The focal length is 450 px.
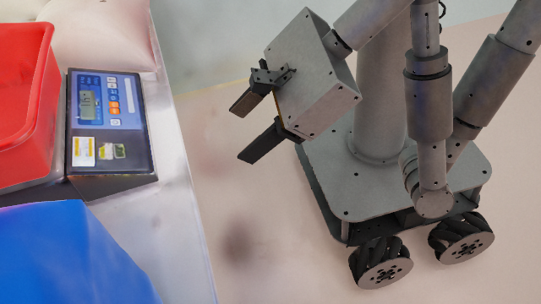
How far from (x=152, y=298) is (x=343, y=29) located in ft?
1.15

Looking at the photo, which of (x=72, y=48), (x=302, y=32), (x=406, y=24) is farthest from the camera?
(x=406, y=24)

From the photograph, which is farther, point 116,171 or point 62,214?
point 116,171

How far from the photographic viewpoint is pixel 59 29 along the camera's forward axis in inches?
32.02

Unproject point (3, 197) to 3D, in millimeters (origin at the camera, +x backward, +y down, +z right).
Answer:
(-625, 63, -369)

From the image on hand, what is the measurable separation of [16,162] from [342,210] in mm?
879

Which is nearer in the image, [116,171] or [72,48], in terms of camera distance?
[116,171]

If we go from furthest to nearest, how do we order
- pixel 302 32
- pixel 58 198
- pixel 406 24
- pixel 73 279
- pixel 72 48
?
pixel 406 24 > pixel 72 48 > pixel 58 198 > pixel 302 32 > pixel 73 279

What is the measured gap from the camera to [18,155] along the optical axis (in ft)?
1.86

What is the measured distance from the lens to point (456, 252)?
53.14 inches

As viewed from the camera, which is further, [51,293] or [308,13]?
[308,13]

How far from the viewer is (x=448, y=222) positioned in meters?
1.33

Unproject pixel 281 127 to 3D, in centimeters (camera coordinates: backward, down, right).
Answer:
(-52.7, -2.9, 1.3)

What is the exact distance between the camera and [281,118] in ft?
1.75

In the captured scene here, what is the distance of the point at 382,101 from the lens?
3.860 feet

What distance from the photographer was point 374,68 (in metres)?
1.11

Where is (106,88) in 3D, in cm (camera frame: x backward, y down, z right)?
(-77.7, -11.0, -28.3)

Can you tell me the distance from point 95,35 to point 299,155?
904mm

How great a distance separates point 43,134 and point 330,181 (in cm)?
87.2

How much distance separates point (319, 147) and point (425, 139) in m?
0.82

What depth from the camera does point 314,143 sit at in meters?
1.44

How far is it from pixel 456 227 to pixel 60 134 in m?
1.10

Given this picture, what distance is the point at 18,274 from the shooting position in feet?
0.79
